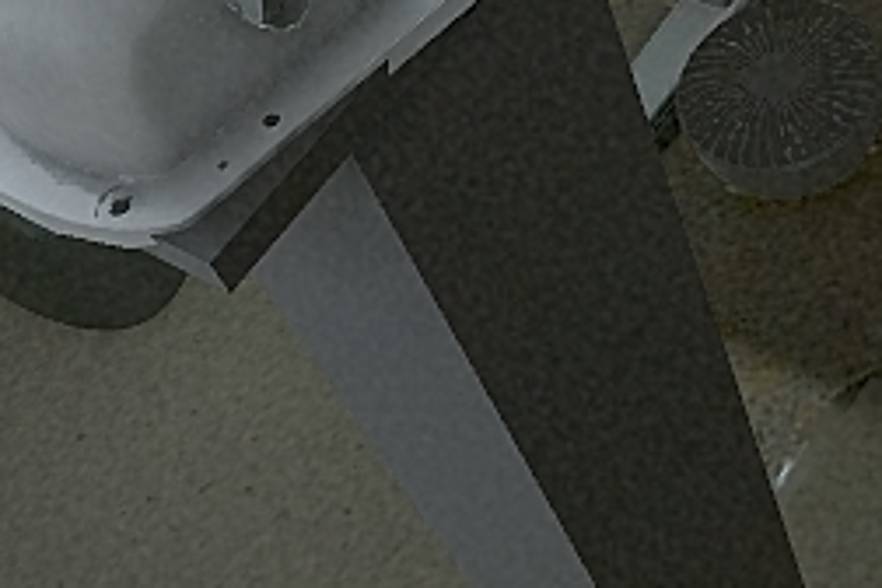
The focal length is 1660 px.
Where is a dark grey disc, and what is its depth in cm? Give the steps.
Position in the image: (747, 131)
Opposite edges: (711, 170), (860, 21)
Size in pixels = √((860 − 711)² + (170 − 21)²) = 211 px
Actual size ≈ 21.3 cm
Depth = focal length × actual size / size in pixels = 1660 × 21.3 / 211 = 167.6 cm
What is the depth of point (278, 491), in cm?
156.9
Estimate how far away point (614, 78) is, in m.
0.710
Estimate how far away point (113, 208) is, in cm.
55.1
